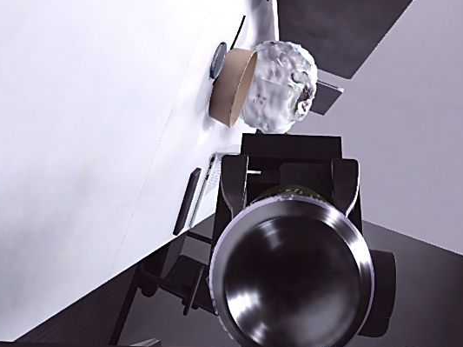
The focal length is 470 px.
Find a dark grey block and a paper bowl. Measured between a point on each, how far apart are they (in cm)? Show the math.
Dark grey block: pixel (185, 210), depth: about 107.9 cm
Paper bowl: pixel (234, 70), depth: about 98.0 cm
Gap across the image: about 33.2 cm
Depth gap = 107.9 - 98.0 = 9.9 cm
Straight-line distance = sqrt(gap across the image^2 + depth gap^2) = sqrt(33.2^2 + 9.9^2) = 34.6 cm
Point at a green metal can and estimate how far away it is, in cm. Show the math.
Position in the image: (295, 285)
Edges: (231, 220), (351, 340)
Size in pixels = sqrt((351 - 231)^2 + (340 - 220)^2) = 170 px
Actual size: about 5.6 cm
Depth = focal length * actual size / size in pixels = 470 * 5.6 / 170 = 15.5 cm
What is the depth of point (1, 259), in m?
0.390
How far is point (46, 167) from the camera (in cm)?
41.2
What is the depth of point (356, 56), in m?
1.631
